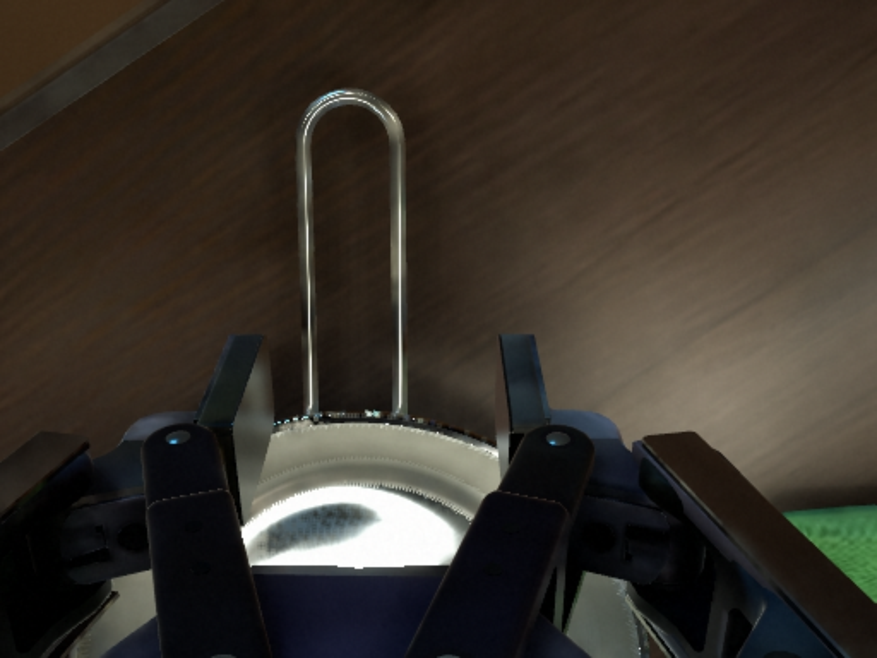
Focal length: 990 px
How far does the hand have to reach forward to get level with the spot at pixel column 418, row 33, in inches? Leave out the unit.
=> 1.8
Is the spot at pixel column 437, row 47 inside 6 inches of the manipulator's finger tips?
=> Yep
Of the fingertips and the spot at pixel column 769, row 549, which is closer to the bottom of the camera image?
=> The spot at pixel column 769, row 549
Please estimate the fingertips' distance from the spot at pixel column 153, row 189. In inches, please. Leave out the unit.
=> 2.8
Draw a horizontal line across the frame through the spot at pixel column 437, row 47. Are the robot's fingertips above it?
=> Nope
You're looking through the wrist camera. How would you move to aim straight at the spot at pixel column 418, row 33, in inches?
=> 0.3 to the right, then 2.4 up
